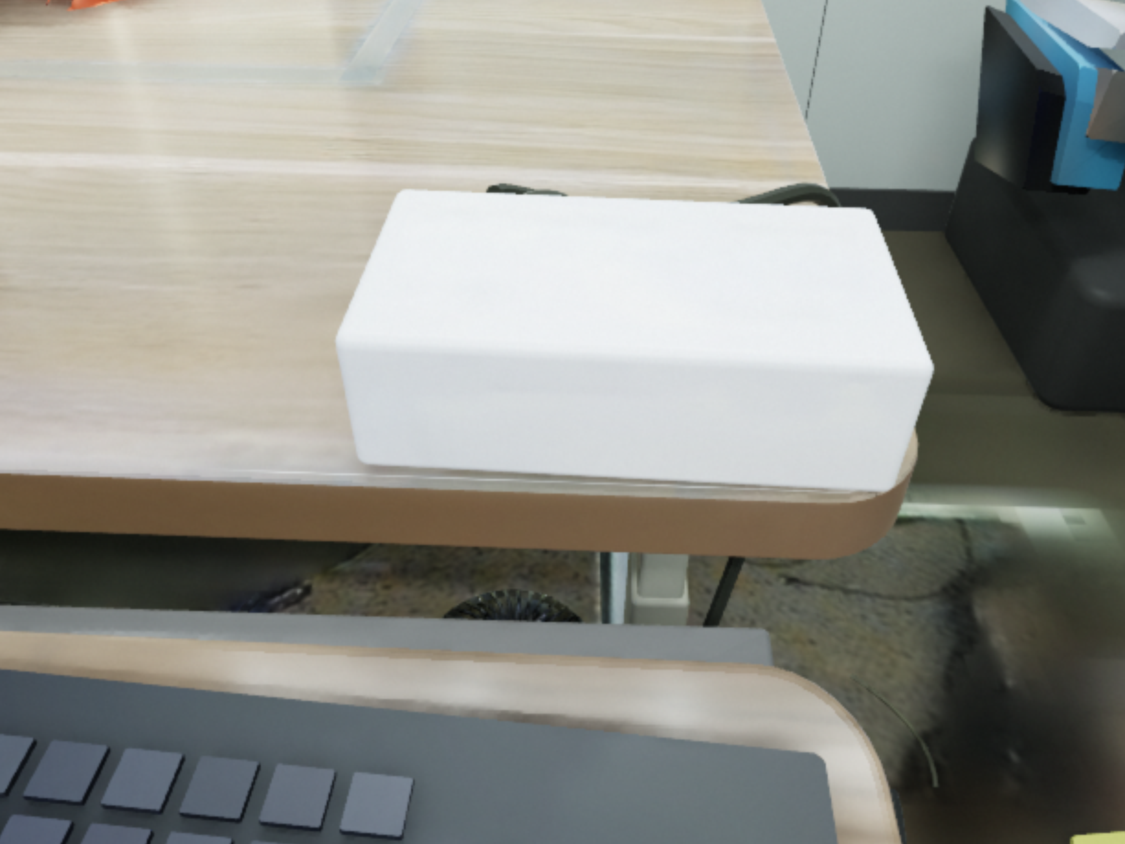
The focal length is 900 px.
Can I get the width of the white power strip box at pixel (839, 366)?

~0.079 m

How long would the white power strip box at pixel (839, 366) be if I held it up to a ruler?

~0.136 m

How far away from the viewer does the white power strip box at pixel (839, 366) sit?

~0.204 m

